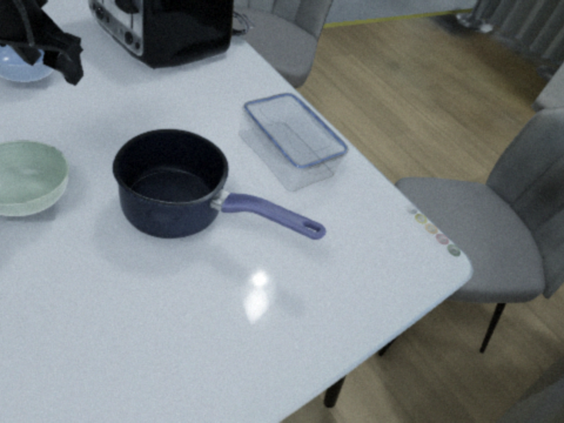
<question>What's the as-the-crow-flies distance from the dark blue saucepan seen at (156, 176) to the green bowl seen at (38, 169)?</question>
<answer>roughly 17.5 cm</answer>
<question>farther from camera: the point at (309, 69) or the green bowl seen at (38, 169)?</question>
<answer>The point at (309, 69), by depth.</answer>
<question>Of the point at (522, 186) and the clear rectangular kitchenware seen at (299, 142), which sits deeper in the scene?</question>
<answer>The point at (522, 186), I'd say.</answer>
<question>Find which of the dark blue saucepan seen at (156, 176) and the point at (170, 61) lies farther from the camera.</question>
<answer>The point at (170, 61), by depth.</answer>
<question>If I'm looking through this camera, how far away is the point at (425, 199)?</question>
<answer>128.8 cm, roughly.</answer>
